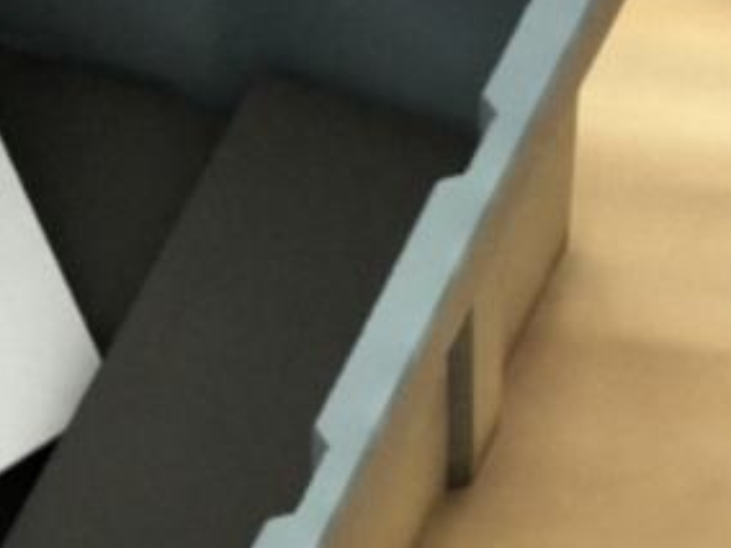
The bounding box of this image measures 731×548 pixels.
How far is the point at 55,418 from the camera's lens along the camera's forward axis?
6.183 feet

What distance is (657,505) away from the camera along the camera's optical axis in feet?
6.235

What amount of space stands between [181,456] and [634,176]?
0.200 meters

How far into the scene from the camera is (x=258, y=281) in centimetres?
190.6

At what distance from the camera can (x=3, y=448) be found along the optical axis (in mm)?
1861

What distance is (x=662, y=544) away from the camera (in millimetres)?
1892

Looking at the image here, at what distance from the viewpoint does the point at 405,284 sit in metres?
1.746

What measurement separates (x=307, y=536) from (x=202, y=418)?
0.185 m

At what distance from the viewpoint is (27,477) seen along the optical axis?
1.903 m

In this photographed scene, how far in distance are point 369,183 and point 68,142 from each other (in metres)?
0.112

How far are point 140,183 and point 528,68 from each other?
0.219 metres

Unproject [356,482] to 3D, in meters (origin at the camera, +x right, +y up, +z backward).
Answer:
(-0.003, -0.059, -1.711)

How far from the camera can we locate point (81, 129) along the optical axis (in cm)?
198.2

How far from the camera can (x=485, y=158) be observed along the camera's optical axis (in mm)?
1771

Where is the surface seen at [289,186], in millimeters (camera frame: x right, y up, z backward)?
(-24, 28, -1928)

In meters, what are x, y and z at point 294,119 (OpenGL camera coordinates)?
(-0.023, 0.050, -1.943)
